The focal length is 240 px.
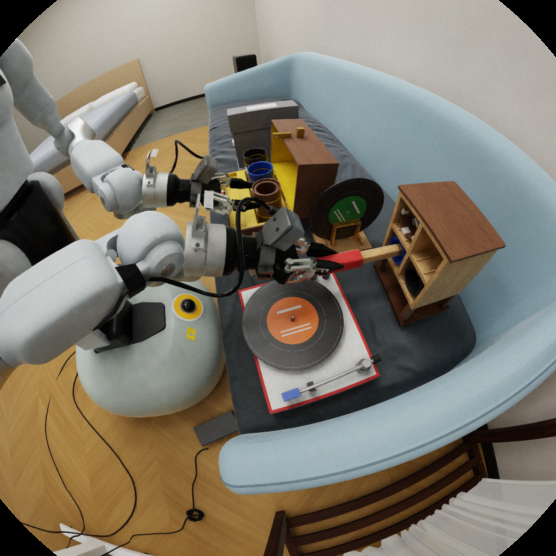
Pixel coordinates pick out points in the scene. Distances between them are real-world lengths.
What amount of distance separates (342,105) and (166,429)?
4.813 feet

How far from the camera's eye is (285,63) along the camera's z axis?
1.161m

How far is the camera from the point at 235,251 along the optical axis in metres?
0.312

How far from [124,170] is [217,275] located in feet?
1.014

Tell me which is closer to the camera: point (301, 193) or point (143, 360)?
point (301, 193)

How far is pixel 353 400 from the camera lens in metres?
0.385

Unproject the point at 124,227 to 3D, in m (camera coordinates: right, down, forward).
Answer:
(-0.196, -0.065, 0.265)

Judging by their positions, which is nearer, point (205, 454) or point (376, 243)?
point (376, 243)

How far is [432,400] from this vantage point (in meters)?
0.211

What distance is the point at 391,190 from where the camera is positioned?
0.727m

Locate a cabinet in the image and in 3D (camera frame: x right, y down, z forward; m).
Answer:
(437, 254), at (0.267, -0.039, 0.347)

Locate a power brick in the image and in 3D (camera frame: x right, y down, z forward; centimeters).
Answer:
[213,433], at (-20.8, 49.7, 65.8)

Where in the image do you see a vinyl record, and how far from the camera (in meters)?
(335,200), 0.448 meters

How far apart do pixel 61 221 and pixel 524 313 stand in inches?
38.26

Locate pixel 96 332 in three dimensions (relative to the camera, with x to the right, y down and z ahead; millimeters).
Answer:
(-466, 140, 499)

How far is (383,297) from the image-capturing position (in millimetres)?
490

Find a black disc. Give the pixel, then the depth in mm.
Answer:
[316,346], 381 mm

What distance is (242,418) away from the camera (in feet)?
1.267

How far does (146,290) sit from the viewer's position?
2.353 ft

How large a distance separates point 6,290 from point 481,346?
82.0 cm

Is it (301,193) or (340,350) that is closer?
(340,350)
